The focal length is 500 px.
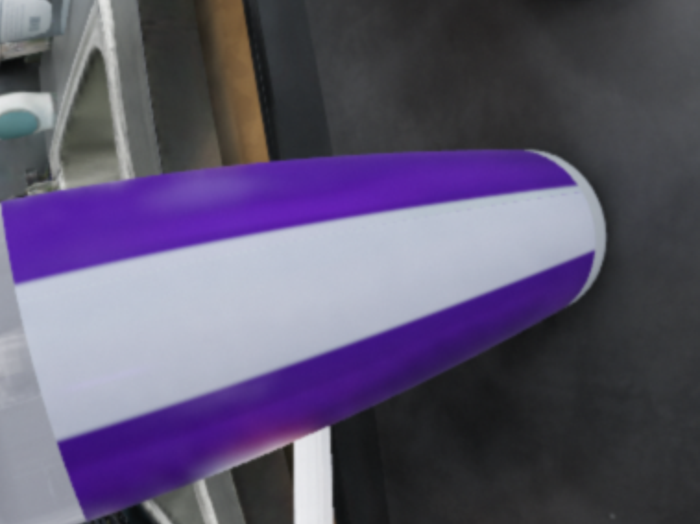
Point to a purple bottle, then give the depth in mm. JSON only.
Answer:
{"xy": [381, 257], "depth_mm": 70}

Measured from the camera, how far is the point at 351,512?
0.25 meters

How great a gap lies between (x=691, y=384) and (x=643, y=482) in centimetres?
3.5

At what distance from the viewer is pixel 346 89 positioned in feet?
0.63

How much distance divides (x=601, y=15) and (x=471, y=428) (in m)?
0.14

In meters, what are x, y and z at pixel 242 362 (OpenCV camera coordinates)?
(-0.012, 0.012, 0.055)

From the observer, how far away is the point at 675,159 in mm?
104

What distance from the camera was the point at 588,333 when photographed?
0.13 m

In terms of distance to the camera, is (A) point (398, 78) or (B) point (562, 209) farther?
(A) point (398, 78)

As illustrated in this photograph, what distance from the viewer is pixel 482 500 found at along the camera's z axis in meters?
0.17

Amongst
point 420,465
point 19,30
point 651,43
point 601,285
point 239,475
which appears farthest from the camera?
point 19,30

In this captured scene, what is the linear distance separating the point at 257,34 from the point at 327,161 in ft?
0.60

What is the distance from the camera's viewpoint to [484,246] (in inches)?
3.32

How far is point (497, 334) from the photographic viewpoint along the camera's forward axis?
0.10 metres

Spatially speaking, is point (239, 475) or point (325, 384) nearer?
point (325, 384)

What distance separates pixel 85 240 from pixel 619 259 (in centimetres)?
12.4

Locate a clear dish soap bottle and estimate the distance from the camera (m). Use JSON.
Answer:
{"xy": [19, 10], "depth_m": 0.408}

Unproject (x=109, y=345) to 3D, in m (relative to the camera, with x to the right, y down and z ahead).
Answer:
(-0.024, 0.008, 0.046)

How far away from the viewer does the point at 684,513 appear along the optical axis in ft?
0.36
